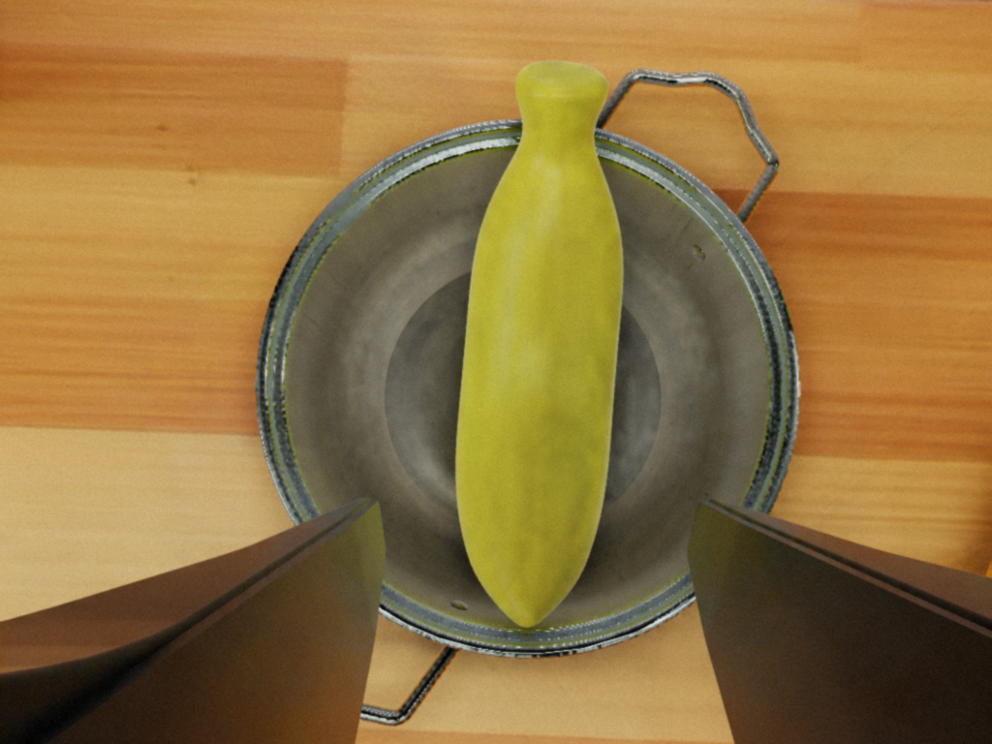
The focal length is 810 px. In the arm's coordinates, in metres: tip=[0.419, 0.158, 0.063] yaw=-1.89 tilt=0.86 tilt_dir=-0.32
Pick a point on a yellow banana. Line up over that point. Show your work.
Yellow banana: at (533, 436)
Going straight down, the gripper lands at: (529, 517)
Gap right in the picture ≈ 0.001 m
Gap up in the picture ≈ 0.014 m
Picture right, in the arm's axes = (cos(yaw), sin(yaw)) = (cos(-1.89), sin(-1.89)) = (-0.314, -0.949)
Picture up, in the arm's axes = (-sin(yaw), cos(yaw)) = (0.949, -0.314)
Move = gap right × picture right + gap up × picture up = 0.001 × (-0.314, -0.949) + 0.014 × (0.949, -0.314) = (0.013, -0.005) m
Target = tip + move = (0.419, 0.158) + (0.013, -0.005) = (0.432, 0.153) m
Length of the move = √(0.013² + (-0.005)²) = 0.014 m
Already lined up (within 0.02 m)? 0.014 < 0.02, so yes
